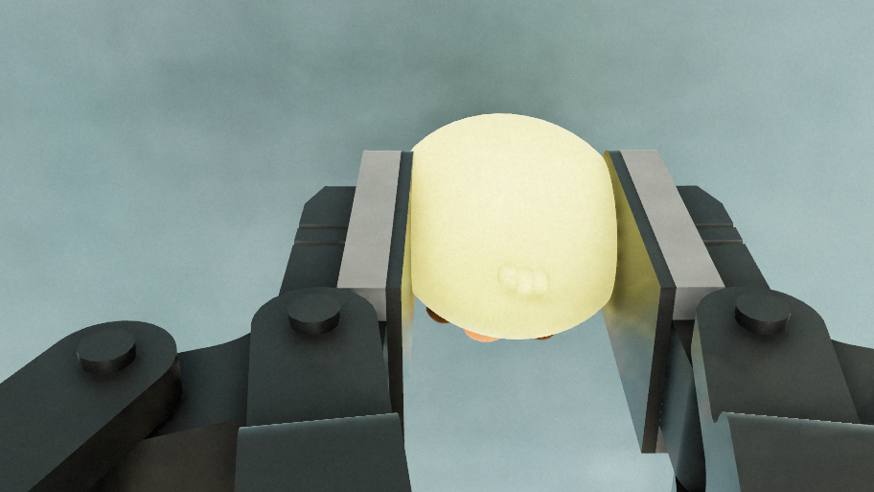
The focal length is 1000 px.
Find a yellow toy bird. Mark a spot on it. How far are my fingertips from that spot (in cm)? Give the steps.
Where the fingertips would meet: pixel (509, 235), depth ≈ 13.4 cm
Yellow toy bird: pixel (491, 247), depth ≈ 12.0 cm
Ahead = object depth - fingertip depth = 12.0 - 13.4 = -1.4 cm
Right of the fingertips ≈ -0.3 cm
Down from the fingertips ≈ 0.1 cm
Straight-line distance = √(ahead² + right² + down²) = √((-1.4)² + (-0.3)² + 0.1²) = 1.4 cm
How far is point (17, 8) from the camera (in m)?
0.163
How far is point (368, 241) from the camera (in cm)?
11.1
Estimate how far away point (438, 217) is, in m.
0.123
